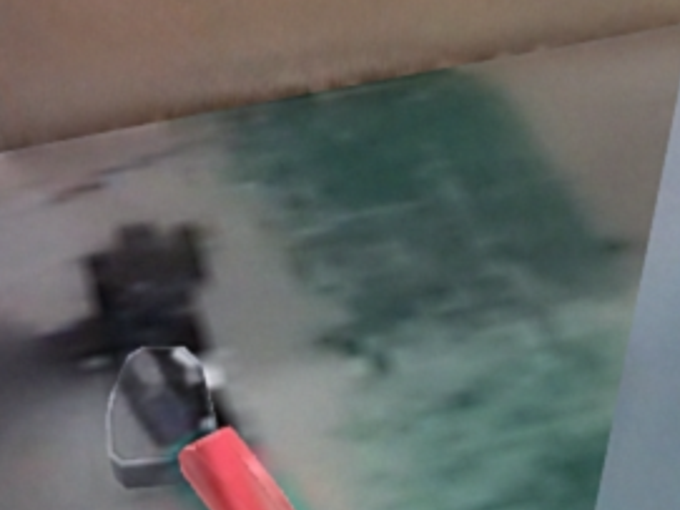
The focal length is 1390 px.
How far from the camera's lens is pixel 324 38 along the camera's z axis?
605 millimetres

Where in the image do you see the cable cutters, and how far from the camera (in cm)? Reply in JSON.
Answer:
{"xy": [159, 423], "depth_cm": 45.8}

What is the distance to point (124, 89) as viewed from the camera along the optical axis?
59.4 cm

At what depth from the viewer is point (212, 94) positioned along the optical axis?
60.8 centimetres

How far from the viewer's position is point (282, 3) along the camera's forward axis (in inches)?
23.12

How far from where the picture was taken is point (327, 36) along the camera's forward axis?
23.81 inches
